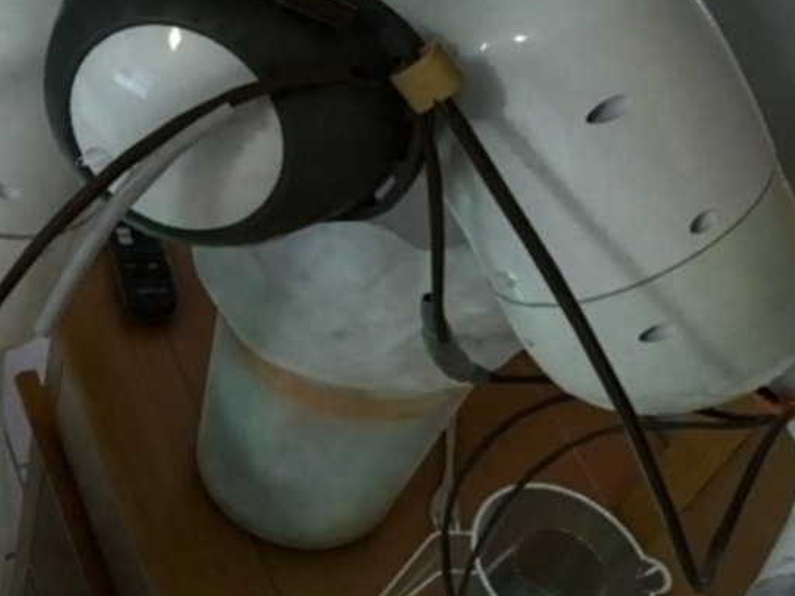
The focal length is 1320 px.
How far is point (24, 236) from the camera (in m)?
0.524
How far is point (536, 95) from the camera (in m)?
0.417
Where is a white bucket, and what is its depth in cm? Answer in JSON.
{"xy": [252, 436], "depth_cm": 91.3}
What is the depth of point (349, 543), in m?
1.017
